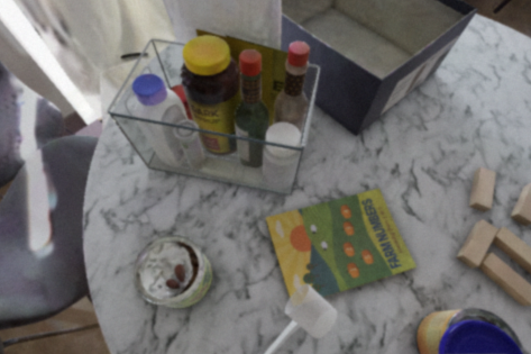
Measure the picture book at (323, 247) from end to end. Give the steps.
Physical size ≈ 19.0 cm
Edge pixels: (278, 262), (396, 225)
Apparent size = √((396 - 278)² + (262 - 225)²) = 124 px
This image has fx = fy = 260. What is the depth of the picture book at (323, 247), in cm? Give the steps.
Depth = focal length · physical size / apparent size = 260 · 19.0 / 124 = 39.8 cm
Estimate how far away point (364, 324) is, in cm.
34.9
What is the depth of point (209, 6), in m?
0.327
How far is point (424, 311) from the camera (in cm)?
35.7
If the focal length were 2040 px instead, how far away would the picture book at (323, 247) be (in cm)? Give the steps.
Depth = focal length · physical size / apparent size = 2040 · 19.0 / 124 = 312.6 cm
